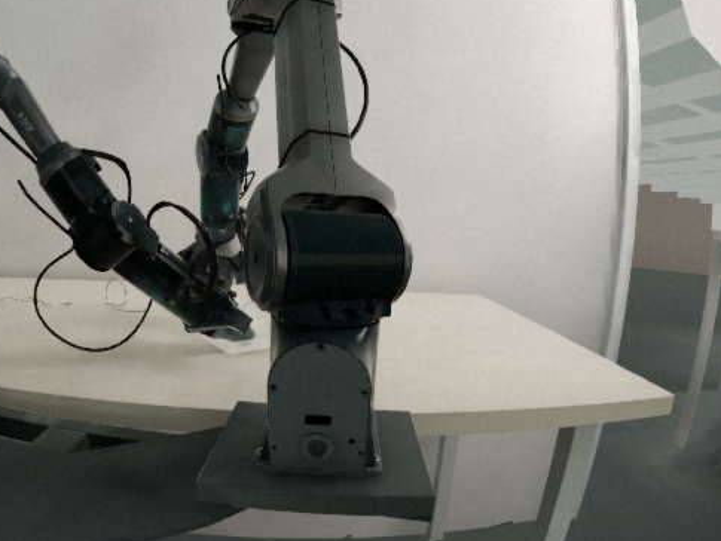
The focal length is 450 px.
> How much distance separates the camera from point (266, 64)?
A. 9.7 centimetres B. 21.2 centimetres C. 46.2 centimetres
C. 46.2 centimetres
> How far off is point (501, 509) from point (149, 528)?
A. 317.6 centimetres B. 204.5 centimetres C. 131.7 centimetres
C. 131.7 centimetres
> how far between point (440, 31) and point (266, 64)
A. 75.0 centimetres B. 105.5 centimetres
A. 75.0 centimetres
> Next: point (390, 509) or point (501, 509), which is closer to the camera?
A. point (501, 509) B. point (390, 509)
B. point (390, 509)
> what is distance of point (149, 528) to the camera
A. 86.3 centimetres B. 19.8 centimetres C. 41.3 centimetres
B. 19.8 centimetres
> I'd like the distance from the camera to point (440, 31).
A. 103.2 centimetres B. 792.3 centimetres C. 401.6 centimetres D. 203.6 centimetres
A. 103.2 centimetres
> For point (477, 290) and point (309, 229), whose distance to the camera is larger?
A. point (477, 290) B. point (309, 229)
A. point (477, 290)
